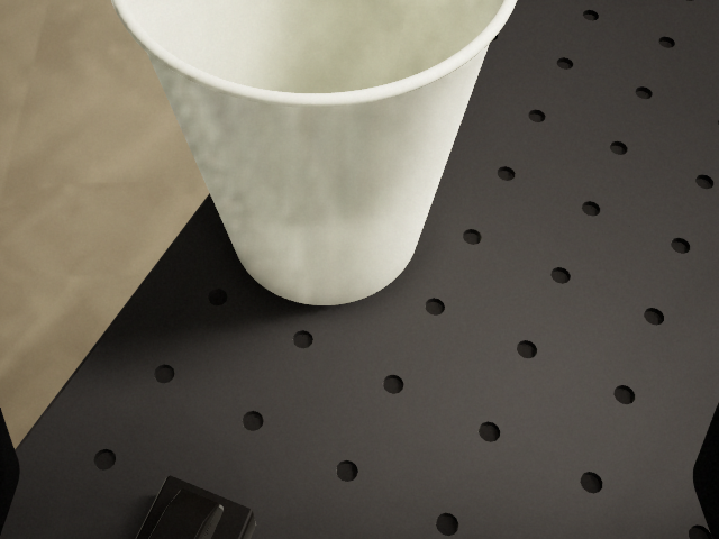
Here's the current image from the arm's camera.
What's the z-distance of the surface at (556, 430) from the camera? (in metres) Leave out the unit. 0.235
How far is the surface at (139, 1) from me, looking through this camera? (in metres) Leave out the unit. 0.192
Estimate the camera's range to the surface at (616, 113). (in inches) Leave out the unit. 11.7
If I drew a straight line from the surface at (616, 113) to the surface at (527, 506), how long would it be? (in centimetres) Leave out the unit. 14.7
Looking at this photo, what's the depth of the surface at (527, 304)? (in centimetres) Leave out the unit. 25.6
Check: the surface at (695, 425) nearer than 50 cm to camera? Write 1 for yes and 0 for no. 1
